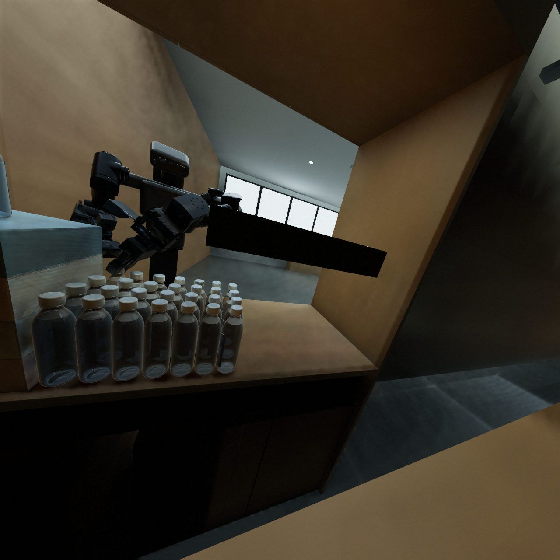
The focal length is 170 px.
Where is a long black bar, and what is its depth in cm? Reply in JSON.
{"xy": [276, 246], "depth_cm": 39.5}
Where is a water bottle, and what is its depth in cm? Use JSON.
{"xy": [128, 361], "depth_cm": 38.6}
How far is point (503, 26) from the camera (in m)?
0.391
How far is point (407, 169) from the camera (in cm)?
67.4
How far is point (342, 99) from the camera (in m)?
0.678
